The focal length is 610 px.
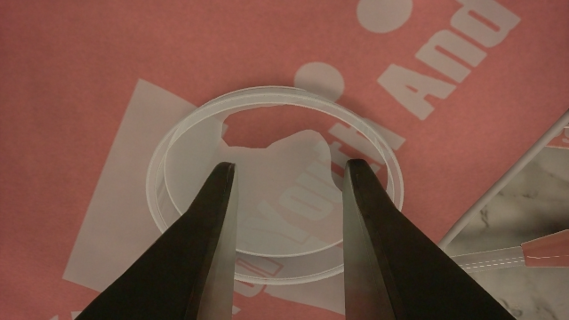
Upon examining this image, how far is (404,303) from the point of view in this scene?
0.106 m

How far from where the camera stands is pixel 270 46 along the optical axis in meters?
0.143

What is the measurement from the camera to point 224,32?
14.2 centimetres

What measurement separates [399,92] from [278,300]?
0.276 ft

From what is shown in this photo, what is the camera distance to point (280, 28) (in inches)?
5.48

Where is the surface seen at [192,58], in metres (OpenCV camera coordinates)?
(-0.022, -0.024, 0.147)

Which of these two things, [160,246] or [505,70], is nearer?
[160,246]

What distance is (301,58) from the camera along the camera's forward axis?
144 millimetres

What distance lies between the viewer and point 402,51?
0.140 meters

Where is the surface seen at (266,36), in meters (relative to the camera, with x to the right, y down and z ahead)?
(-0.004, -0.029, 0.142)

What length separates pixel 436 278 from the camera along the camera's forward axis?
0.112m

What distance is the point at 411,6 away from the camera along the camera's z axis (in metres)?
0.133

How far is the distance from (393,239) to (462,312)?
24 mm

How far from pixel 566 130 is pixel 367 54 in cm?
7.9

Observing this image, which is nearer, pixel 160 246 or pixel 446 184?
pixel 160 246

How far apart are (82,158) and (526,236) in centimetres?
16.7

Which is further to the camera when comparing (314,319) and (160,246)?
(314,319)

